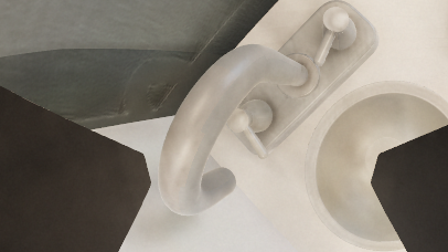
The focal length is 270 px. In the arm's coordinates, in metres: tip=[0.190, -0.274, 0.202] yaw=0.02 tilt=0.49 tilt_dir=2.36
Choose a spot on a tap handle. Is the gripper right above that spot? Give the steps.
Tap handle: pixel (248, 118)
Spot straight below the gripper: (323, 117)
Offset right in the picture ≈ -0.047 m
Offset up in the picture ≈ 0.003 m
Picture right, in the arm's axes = (cos(yaw), sin(yaw)) = (cos(0.02), sin(0.02)) = (1.000, 0.020)
Picture up, in the arm's axes = (-sin(yaw), cos(yaw)) = (-0.020, 1.000)
Move = offset right · picture right + offset up · picture up = -0.047 · (1.000, 0.020) + 0.003 · (-0.020, 1.000) = (-0.047, 0.002) m
Target = tip + move = (0.190, -0.274) + (-0.047, 0.002) = (0.143, -0.272) m
Distance to move = √((-0.047)² + 0.002²) = 0.047 m
Lined up (within 0.02 m)? 0.047 ≥ 0.02, so no
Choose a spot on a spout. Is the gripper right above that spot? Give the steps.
Spout: pixel (205, 188)
Spot straight below the gripper: (323, 117)
Offset right in the picture ≈ -0.046 m
Offset up in the picture ≈ -0.027 m
Picture right, in the arm's axes = (cos(yaw), sin(yaw)) = (cos(0.02), sin(0.02)) = (1.000, 0.020)
Picture up, in the arm's axes = (-sin(yaw), cos(yaw)) = (-0.020, 1.000)
Move = offset right · picture right + offset up · picture up = -0.046 · (1.000, 0.020) + (-0.027) · (-0.020, 1.000) = (-0.045, -0.028) m
Target = tip + move = (0.190, -0.274) + (-0.045, -0.028) = (0.145, -0.302) m
Distance to move = √((-0.045)² + (-0.028)²) = 0.053 m
Lined up (within 0.02 m)? 0.053 ≥ 0.02, so no
